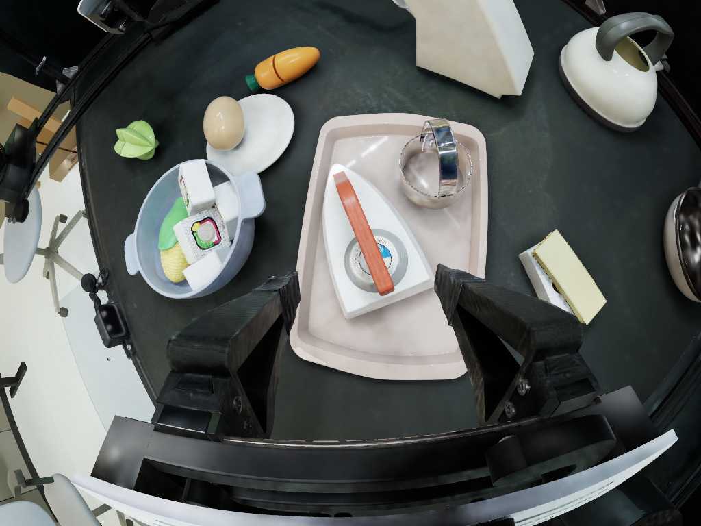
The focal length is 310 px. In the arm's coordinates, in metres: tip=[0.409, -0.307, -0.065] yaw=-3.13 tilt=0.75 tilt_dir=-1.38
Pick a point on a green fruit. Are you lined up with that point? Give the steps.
Green fruit: pixel (138, 131)
Going straight down, the gripper lands at: (373, 276)
Offset right in the picture ~ -0.271 m
Offset up in the picture ~ 0.186 m
Picture right, in the arm's axes = (cos(yaw), sin(yaw)) = (cos(-3.13), sin(-3.13)) = (-1.000, -0.012)
Picture up, in the arm's axes = (-sin(yaw), cos(yaw)) = (0.012, -1.000)
Move = offset right * picture right + offset up * picture up = -0.271 * (-1.000, -0.012) + 0.186 * (0.012, -1.000) = (0.273, -0.183) m
Goal = tip + move = (0.409, -0.307) + (0.273, -0.183) = (0.682, -0.490) m
Distance to move = sqrt(0.273**2 + (-0.183)**2) = 0.329 m
Lined up (within 0.02 m)? 0.329 >= 0.02, so no
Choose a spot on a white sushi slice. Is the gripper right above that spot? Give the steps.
White sushi slice: pixel (196, 190)
Going straight down, the gripper lands at: (373, 276)
Offset right in the picture ~ -0.135 m
Offset up in the picture ~ 0.075 m
Picture right, in the arm's axes = (cos(yaw), sin(yaw)) = (cos(-3.13), sin(-3.13)) = (-1.000, -0.012)
Picture up, in the arm's axes = (-sin(yaw), cos(yaw)) = (0.012, -1.000)
Move = offset right * picture right + offset up * picture up = -0.135 * (-1.000, -0.012) + 0.075 * (0.012, -1.000) = (0.136, -0.073) m
Goal = tip + move = (0.409, -0.307) + (0.136, -0.073) = (0.545, -0.380) m
Distance to move = sqrt(0.136**2 + (-0.073)**2) = 0.154 m
Lined up (within 0.02 m)? 0.154 >= 0.02, so no
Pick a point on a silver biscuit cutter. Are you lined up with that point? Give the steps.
Silver biscuit cutter: pixel (450, 157)
Going straight down, the gripper lands at: (373, 276)
Offset right in the picture ~ 0.054 m
Offset up in the picture ~ 0.074 m
Picture right, in the arm's axes = (cos(yaw), sin(yaw)) = (cos(-3.13), sin(-3.13)) = (-1.000, -0.012)
Picture up, in the arm's axes = (-sin(yaw), cos(yaw)) = (0.012, -1.000)
Move = offset right * picture right + offset up * picture up = 0.054 * (-1.000, -0.012) + 0.074 * (0.012, -1.000) = (-0.053, -0.075) m
Goal = tip + move = (0.409, -0.307) + (-0.053, -0.075) = (0.356, -0.382) m
Distance to move = sqrt((-0.053)**2 + (-0.075)**2) = 0.092 m
Lined up (within 0.02 m)? 0.092 >= 0.02, so no
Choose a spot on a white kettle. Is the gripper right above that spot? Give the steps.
White kettle: pixel (606, 60)
Going straight down, the gripper lands at: (373, 276)
Offset right in the picture ~ 0.238 m
Offset up in the picture ~ 0.192 m
Picture right, in the arm's axes = (cos(yaw), sin(yaw)) = (cos(-3.13), sin(-3.13)) = (-1.000, -0.012)
Picture up, in the arm's axes = (-sin(yaw), cos(yaw)) = (0.012, -1.000)
Move = offset right * picture right + offset up * picture up = 0.238 * (-1.000, -0.012) + 0.192 * (0.012, -1.000) = (-0.236, -0.195) m
Goal = tip + move = (0.409, -0.307) + (-0.236, -0.195) = (0.173, -0.502) m
Distance to move = sqrt((-0.236)**2 + (-0.195)**2) = 0.306 m
Lined up (within 0.02 m)? 0.306 >= 0.02, so no
